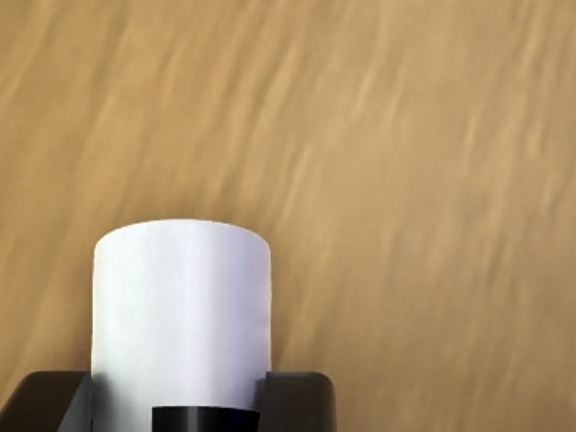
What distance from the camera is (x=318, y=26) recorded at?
0.453 feet

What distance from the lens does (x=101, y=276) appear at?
0.098m

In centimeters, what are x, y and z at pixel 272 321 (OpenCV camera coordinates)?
(-0.2, 1.3, 12.2)

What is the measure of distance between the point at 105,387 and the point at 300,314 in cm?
3.5

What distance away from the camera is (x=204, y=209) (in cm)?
12.8

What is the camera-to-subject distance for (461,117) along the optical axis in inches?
5.23

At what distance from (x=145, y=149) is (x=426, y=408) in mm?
49

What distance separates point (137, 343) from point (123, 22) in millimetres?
61

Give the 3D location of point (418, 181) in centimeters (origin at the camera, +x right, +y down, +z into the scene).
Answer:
(1.7, -0.4, 12.9)

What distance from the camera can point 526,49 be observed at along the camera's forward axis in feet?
0.449

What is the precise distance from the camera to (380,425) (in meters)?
0.118

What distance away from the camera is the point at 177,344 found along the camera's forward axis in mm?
92

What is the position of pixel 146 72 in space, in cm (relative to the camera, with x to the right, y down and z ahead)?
(-1.9, -1.9, 13.6)

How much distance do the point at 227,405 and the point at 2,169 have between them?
0.055 meters

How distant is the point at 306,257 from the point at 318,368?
0.014m

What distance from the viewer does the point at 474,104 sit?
13.4cm

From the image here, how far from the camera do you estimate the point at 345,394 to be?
0.119m
